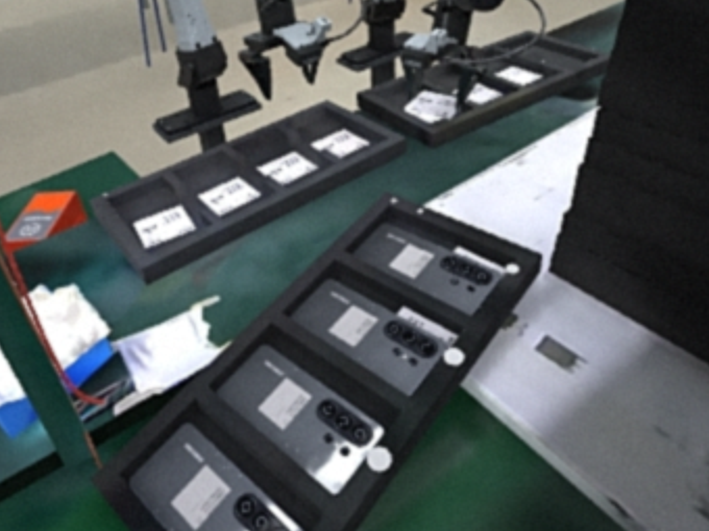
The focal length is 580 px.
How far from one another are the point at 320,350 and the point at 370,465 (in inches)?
5.14

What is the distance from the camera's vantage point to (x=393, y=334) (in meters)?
0.666

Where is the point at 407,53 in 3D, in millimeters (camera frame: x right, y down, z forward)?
(73, -315, 824)

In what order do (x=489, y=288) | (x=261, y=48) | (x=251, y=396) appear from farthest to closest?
(x=261, y=48) > (x=489, y=288) > (x=251, y=396)

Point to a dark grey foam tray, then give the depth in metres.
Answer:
(307,132), 1.059 metres

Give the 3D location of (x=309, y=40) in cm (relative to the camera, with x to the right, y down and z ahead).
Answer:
(-6.8, -32.7, 79.3)

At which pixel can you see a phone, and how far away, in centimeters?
(324, 442), 59.9 centimeters

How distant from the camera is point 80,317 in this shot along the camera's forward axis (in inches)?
25.58

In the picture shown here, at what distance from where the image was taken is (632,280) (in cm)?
66.9

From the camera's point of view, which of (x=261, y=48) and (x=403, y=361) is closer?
(x=403, y=361)

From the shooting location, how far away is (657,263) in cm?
63.8

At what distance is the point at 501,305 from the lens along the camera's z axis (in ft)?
2.181

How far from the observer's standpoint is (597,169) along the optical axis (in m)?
0.645

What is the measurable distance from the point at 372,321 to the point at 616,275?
10.56 inches

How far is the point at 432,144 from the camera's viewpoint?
1.003 meters

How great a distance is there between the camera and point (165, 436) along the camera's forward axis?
61.6 centimetres

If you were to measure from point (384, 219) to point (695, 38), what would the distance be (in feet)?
1.320

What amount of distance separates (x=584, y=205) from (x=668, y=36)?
199 millimetres

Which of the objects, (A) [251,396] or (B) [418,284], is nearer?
(A) [251,396]
